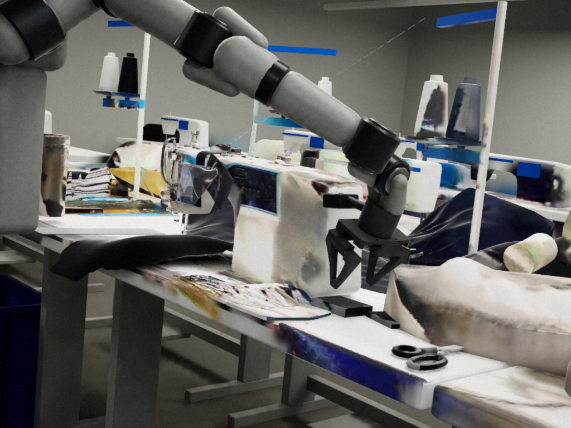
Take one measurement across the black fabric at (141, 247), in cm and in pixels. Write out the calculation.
True span ≈ 30.1 cm
Opposite edges: (53, 265), (202, 236)
Apparent span = √((202 - 53)² + (265 - 236)²) = 152 px
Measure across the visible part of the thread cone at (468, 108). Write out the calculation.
True span ≈ 5.3 cm
Opposite edges: (451, 107), (480, 109)
Apparent span = √((480 - 451)² + (109 - 107)²) = 29 px
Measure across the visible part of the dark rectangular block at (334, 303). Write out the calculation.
True span ≈ 8.7 cm
Opposite edges: (314, 297), (365, 314)
Apparent span = √((365 - 314)² + (314 - 297)²) = 54 px
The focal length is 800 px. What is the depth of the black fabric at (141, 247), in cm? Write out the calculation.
Depth = focal length · true span / apparent span = 800 · 30.1 / 152 = 158.4 cm
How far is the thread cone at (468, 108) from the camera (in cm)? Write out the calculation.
Depth = focal length · true span / apparent span = 800 · 5.3 / 29 = 146.2 cm
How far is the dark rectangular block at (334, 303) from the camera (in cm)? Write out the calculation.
Depth = focal length · true span / apparent span = 800 · 8.7 / 54 = 128.9 cm
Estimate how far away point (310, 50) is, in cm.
255.9
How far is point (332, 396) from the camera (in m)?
2.743
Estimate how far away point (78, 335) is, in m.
2.413
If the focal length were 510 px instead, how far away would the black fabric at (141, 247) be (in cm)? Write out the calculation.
Depth = focal length · true span / apparent span = 510 · 30.1 / 152 = 101.0 cm
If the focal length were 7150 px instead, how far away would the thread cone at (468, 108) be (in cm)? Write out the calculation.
Depth = focal length · true span / apparent span = 7150 · 5.3 / 29 = 1306.7 cm
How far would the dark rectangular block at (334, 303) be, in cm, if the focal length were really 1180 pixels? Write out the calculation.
Depth = focal length · true span / apparent span = 1180 · 8.7 / 54 = 190.1 cm
